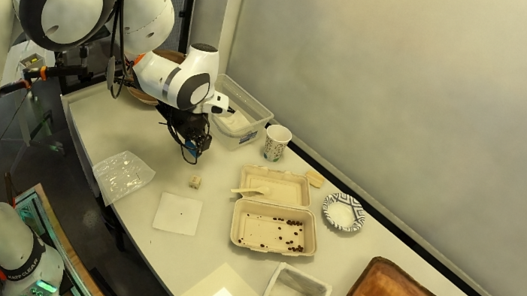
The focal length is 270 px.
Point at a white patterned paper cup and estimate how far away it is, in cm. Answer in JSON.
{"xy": [278, 139], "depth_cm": 96.5}
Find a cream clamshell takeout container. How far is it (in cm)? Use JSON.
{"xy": [265, 232], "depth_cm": 73.7}
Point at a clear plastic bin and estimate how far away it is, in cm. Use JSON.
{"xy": [227, 89], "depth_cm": 108.8}
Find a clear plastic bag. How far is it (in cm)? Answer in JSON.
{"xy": [130, 175], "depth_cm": 69.1}
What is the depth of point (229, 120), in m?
1.04
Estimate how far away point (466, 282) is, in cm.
81.3
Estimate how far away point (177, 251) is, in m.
0.61
